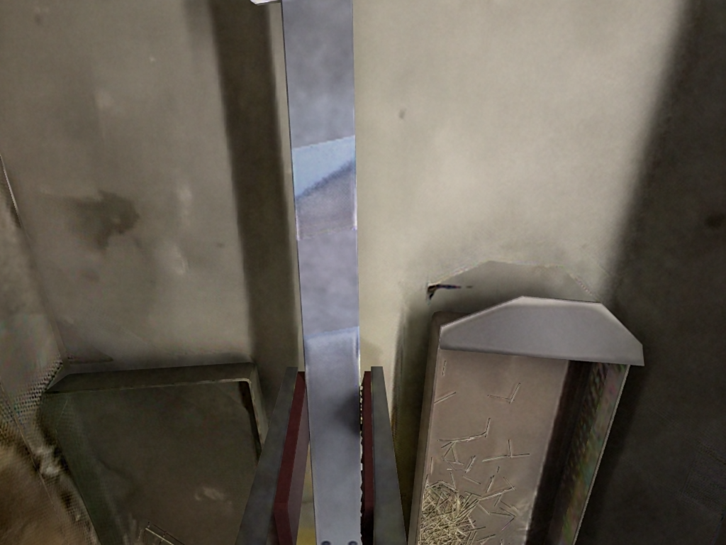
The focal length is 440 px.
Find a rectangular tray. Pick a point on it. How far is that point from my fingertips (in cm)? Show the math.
Where the fingertips would meet: at (335, 395), depth ≈ 13.8 cm
Rectangular tray: at (534, 427), depth ≈ 18.5 cm
Forward = object depth − fingertip depth = 18.5 − 13.8 = 4.7 cm
Right of the fingertips ≈ 8.0 cm
Down from the fingertips ≈ 2.6 cm
Total distance = √(forward² + right² + down²) = √(4.7² + 8.0² + 2.6²) = 9.6 cm
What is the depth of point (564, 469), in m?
0.193
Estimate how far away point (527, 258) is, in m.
0.158
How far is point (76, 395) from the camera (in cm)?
18.6
